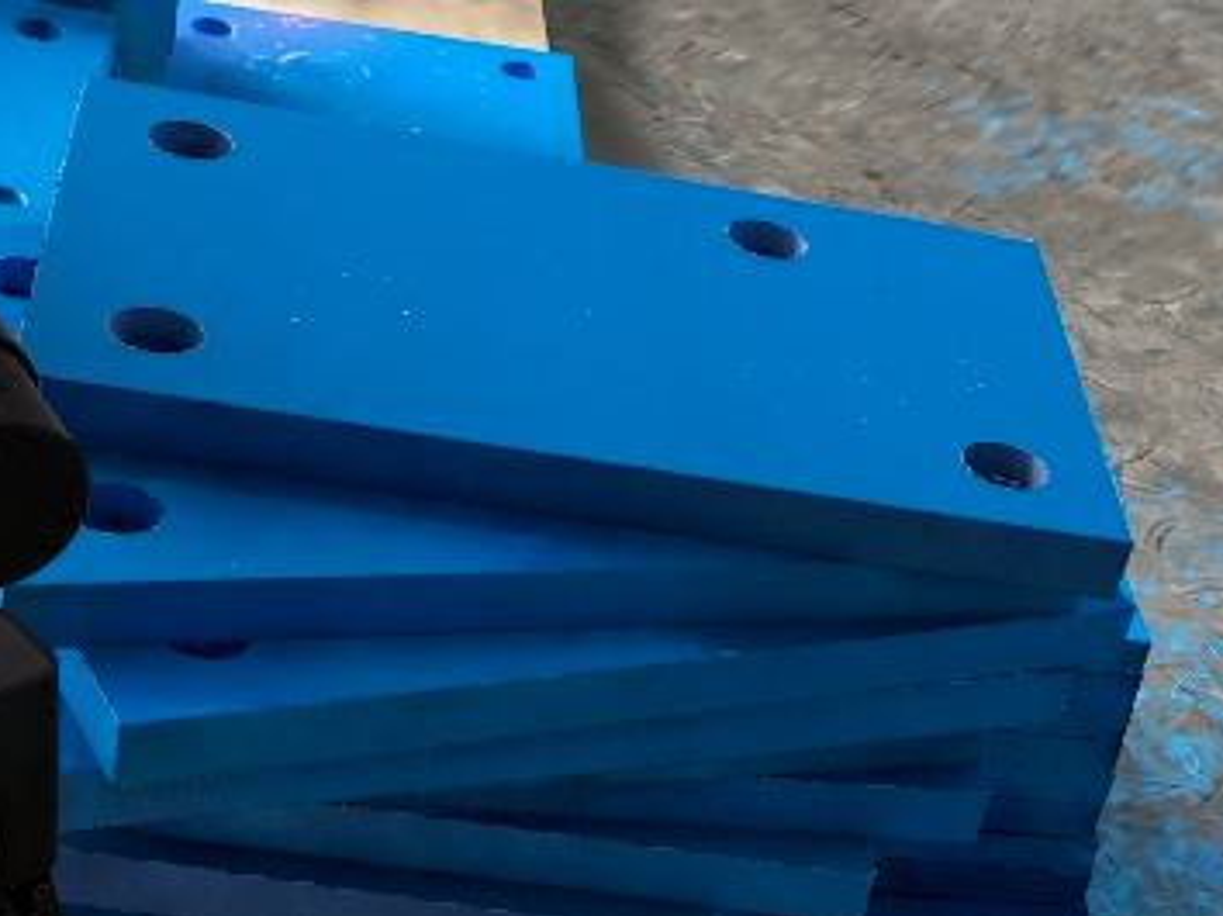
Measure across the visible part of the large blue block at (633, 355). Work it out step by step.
True size ≈ 49.7 cm
Edges: (38, 252), (1101, 437)
Apparent size = √((1101 - 38)² + (437 - 252)²) = 1079 px
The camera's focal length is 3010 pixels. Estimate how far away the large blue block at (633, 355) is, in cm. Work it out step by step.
Distance = focal length · true size / apparent size = 3010 · 49.7 / 1079 = 138.6 cm
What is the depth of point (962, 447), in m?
1.401
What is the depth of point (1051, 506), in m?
1.376
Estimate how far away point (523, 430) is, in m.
1.318
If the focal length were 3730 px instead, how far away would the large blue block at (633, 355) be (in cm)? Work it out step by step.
Distance = focal length · true size / apparent size = 3730 · 49.7 / 1079 = 171.8 cm
